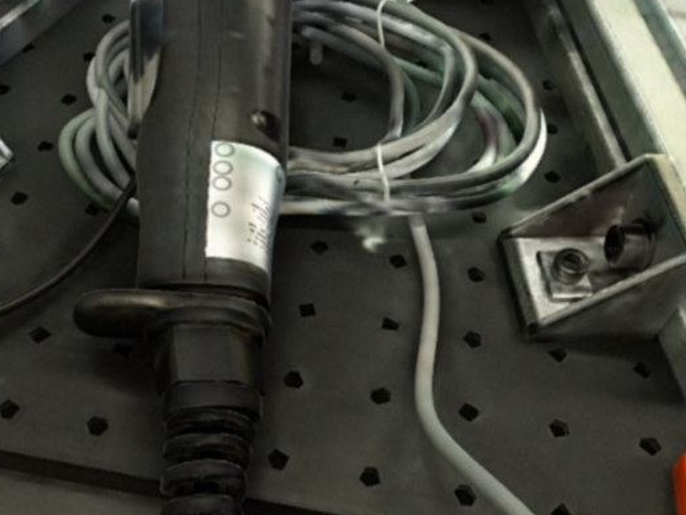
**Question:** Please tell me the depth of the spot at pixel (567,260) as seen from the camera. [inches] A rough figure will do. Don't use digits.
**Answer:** Ten inches.

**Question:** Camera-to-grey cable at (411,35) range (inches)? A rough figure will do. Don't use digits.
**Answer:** Twelve inches.

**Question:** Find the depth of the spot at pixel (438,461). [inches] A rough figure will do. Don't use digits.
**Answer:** Nine inches.

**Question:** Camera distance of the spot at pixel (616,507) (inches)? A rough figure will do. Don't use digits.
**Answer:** Nine inches.

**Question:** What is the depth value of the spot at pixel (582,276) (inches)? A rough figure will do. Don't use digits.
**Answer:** Ten inches.

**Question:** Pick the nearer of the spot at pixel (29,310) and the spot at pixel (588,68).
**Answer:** The spot at pixel (29,310).

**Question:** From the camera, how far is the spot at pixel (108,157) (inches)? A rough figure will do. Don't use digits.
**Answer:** Eleven inches.

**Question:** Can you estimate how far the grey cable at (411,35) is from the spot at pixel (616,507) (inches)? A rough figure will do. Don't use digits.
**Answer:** Seven inches.

